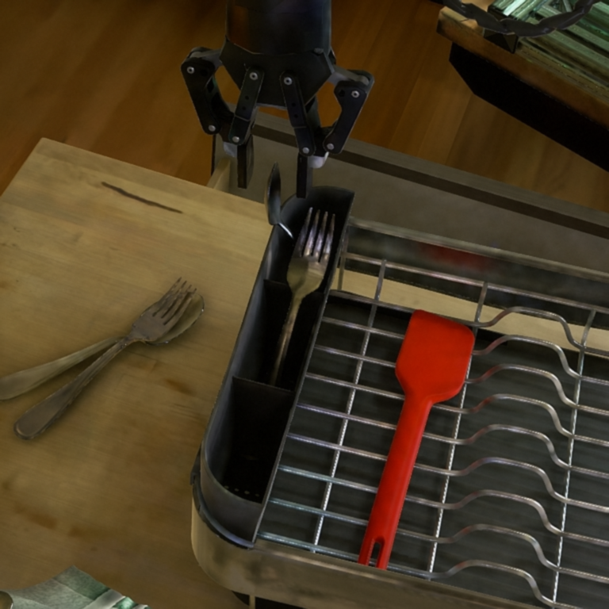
pixel 430,276 camera range:
119.2 cm
distance from camera to the dish rack seen at 506,273:
116.9 cm
the silver fork seen at 31,419 camera distance:
114.6 cm
farthest of pixel 231,501 and the red spatula seen at 442,351:
The red spatula seen at 442,351
the silver spoon seen at 274,215 range from camera:
109.2 cm
pixel 461,578 camera distance:
105.8 cm
nearer item, pixel 564,348 vs pixel 210,472:
Pixel 210,472
